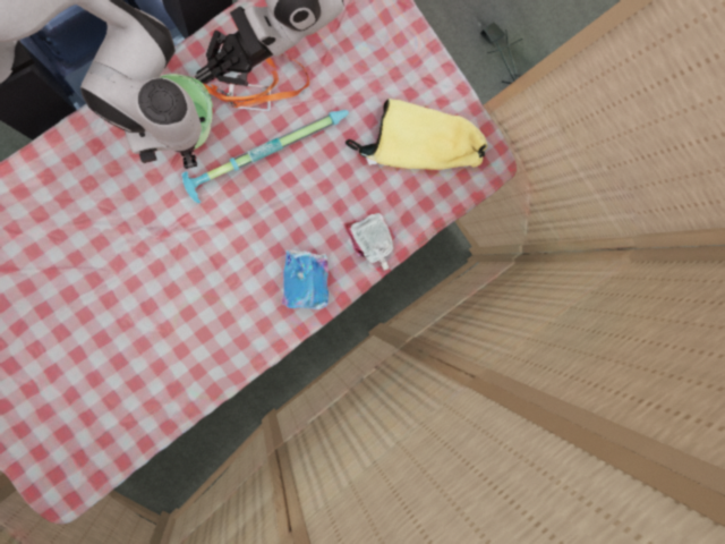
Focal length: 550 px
the toy water gun at pixel (232, 164) distance from the blue plastic pack at pixel (301, 283) - 1.0 ft
the orange lanyard at pixel (250, 94) to the spot at (482, 520) straight line - 3.3 ft
distance from the yellow cloth at pixel (400, 127) to the spot at (636, 151) - 1.7 ft
the toy water gun at pixel (232, 164) depth estimate - 4.1 ft
